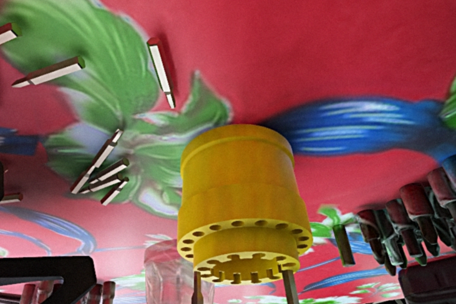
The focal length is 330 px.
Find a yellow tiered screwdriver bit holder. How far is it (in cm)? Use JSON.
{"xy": [266, 226], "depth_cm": 10.9}
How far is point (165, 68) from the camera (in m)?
0.10
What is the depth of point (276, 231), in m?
0.11
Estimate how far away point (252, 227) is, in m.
0.11
